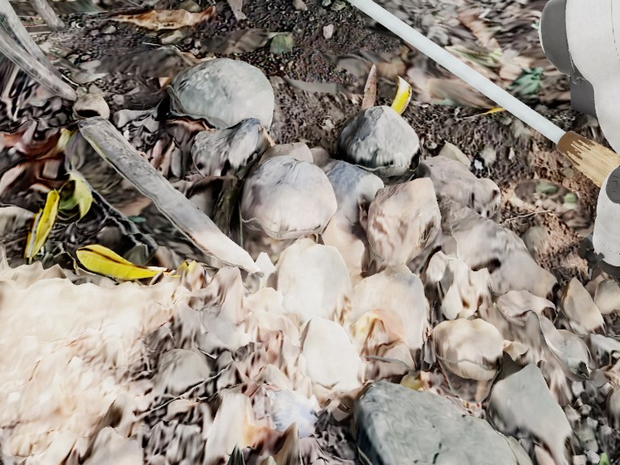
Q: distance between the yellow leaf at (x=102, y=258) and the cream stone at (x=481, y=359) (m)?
0.61 m
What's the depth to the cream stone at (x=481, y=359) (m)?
2.88 m
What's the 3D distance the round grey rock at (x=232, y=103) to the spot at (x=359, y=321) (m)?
0.47 m
